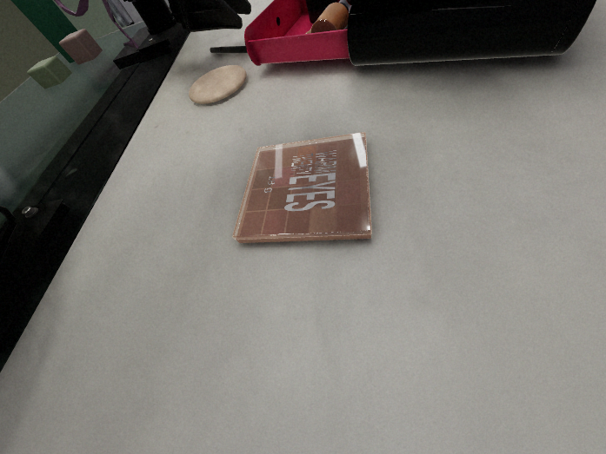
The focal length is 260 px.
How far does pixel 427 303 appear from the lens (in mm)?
153

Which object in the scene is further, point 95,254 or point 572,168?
point 95,254

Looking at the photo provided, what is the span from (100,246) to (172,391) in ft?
0.56

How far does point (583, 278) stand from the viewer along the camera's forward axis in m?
0.14

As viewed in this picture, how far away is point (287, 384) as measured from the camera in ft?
0.49

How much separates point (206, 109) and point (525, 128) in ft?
1.16

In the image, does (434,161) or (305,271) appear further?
(434,161)

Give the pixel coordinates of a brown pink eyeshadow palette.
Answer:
(320, 168)

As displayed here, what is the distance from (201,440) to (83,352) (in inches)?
4.77

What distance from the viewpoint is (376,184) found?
0.21m

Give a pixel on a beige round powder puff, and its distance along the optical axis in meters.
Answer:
[212, 83], 0.364 meters

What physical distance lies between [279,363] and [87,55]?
904mm

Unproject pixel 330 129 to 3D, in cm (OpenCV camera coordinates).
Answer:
(2.8, -10.0, 25.9)

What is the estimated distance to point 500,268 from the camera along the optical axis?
0.502 ft

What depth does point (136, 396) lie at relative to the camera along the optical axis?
6.49 inches

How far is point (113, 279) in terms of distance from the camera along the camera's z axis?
0.22 metres

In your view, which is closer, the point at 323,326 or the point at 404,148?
the point at 323,326

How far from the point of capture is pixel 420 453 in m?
0.12

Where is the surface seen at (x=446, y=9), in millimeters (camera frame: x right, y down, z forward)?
(129, -196, 225)
